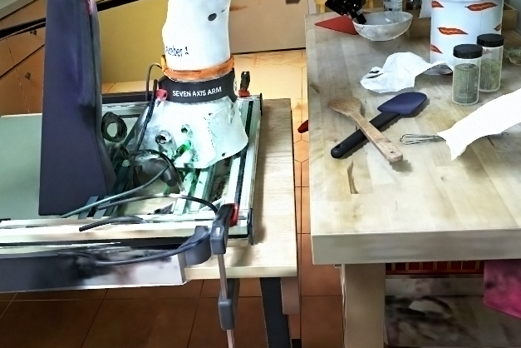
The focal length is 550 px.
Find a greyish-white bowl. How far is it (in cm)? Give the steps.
Position in the image: (370, 30)
Endpoints: (353, 26), (409, 26)
Apparent size = 409 − 353 = 56 px
Actual size ≈ 13.0 cm
Depth = focal length × actual size ÷ apparent size = 550 × 13.0 ÷ 56 = 127.7 cm
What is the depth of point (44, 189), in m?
0.895
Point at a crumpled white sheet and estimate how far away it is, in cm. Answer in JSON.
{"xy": [391, 73], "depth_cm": 114.9}
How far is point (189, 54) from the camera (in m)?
0.886
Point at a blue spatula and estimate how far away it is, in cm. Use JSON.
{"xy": [398, 109], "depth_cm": 101.6}
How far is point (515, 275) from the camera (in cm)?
73.4
